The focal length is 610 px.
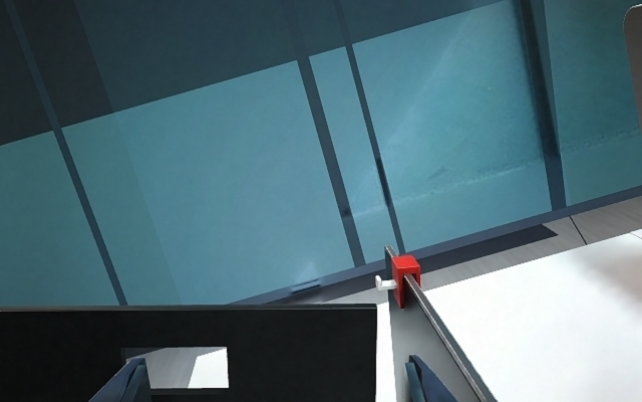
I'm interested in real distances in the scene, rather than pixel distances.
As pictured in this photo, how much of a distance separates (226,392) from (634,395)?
564 millimetres

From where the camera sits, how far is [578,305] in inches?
30.93

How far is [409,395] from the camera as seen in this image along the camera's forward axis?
100mm

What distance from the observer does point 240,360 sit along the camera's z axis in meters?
0.151

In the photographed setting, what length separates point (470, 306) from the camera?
865 mm

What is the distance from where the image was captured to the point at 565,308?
2.583 feet

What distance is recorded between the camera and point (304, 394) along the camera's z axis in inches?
6.05

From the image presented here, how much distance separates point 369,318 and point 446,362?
0.177 m

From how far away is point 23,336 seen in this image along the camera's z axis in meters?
0.149

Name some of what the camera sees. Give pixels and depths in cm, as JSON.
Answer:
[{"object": "red hook", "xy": [399, 268], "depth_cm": 40.3}]

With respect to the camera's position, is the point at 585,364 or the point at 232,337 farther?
the point at 585,364

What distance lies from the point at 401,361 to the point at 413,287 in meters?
0.096

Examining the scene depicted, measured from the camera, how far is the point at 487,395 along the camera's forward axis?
255 mm

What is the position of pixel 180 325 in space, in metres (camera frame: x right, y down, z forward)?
(-0.034, 0.030, 0.149)

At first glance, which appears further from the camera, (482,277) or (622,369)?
(482,277)

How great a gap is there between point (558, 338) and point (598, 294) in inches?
4.50

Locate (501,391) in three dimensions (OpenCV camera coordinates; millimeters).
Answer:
(193, 204, 656)

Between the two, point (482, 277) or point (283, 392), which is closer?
point (283, 392)
